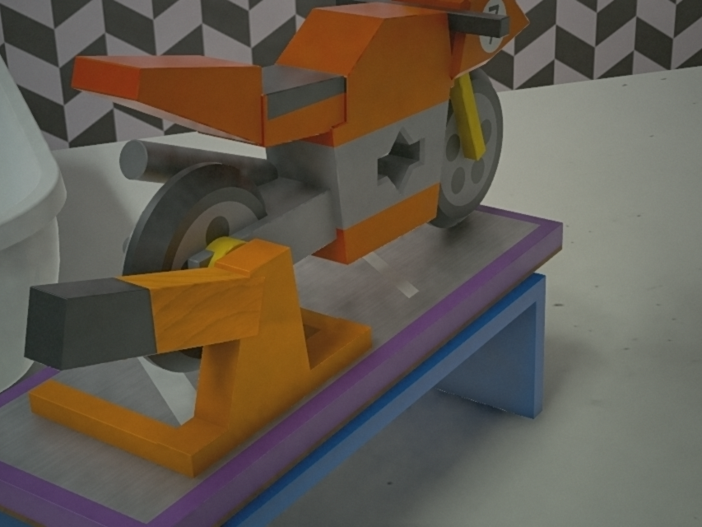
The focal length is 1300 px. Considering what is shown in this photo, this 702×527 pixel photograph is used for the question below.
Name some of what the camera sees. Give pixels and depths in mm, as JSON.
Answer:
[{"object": "paddock stand", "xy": [239, 390], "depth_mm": 279}, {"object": "riser", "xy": [460, 368], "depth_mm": 399}, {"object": "toy motorcycle", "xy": [373, 170], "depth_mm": 323}]

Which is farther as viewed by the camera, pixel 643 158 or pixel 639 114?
pixel 639 114

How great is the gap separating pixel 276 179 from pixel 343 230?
0.068 feet

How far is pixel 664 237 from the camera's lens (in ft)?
1.66

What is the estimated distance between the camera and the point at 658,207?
531mm

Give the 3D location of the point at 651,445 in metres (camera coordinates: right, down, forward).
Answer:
(0.087, 0.053, 0.376)

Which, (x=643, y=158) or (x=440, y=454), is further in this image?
(x=643, y=158)

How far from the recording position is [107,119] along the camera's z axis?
690 mm

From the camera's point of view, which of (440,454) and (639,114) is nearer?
(440,454)

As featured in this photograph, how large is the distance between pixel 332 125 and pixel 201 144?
323 millimetres

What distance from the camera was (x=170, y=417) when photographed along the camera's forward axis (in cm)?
29.6

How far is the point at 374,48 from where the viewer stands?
31.2 centimetres

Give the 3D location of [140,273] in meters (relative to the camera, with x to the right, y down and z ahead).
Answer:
(-0.044, 0.002, 0.273)

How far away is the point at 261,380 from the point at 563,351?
168 mm

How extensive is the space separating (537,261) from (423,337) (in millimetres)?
63

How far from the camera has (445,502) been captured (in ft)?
1.17

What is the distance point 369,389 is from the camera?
312 millimetres

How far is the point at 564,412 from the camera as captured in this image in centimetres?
39.4
